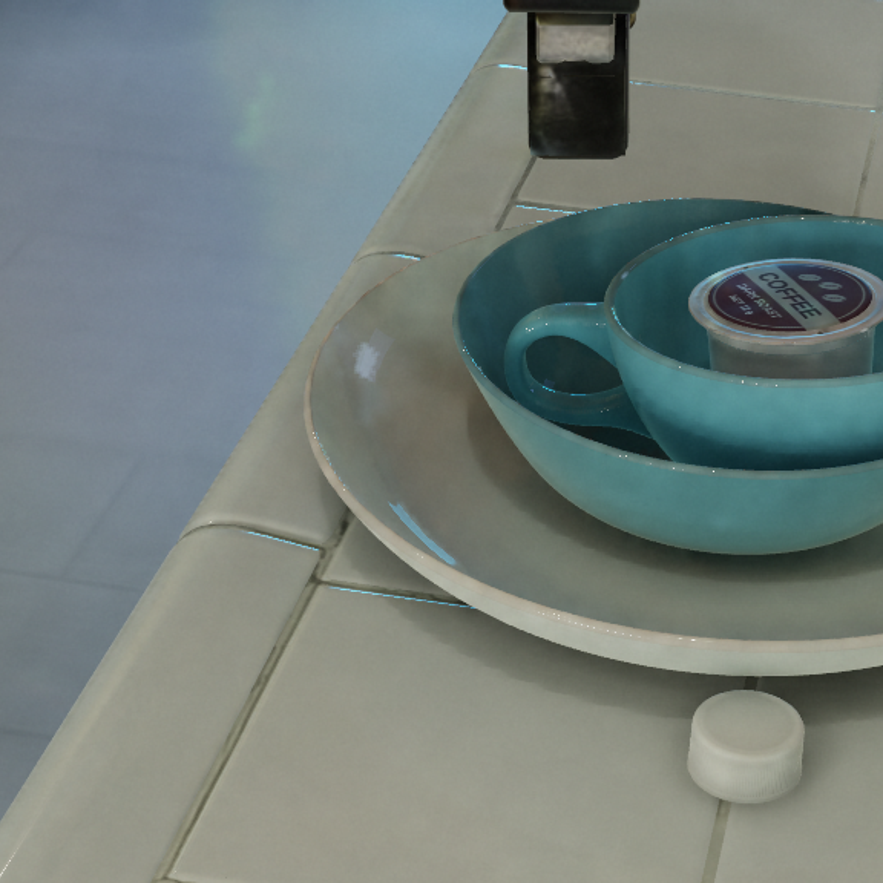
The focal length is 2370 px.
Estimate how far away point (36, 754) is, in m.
1.932
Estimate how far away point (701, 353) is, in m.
0.634
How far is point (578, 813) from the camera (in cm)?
51.8
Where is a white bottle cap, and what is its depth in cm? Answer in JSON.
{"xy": [725, 742], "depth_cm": 52.2}
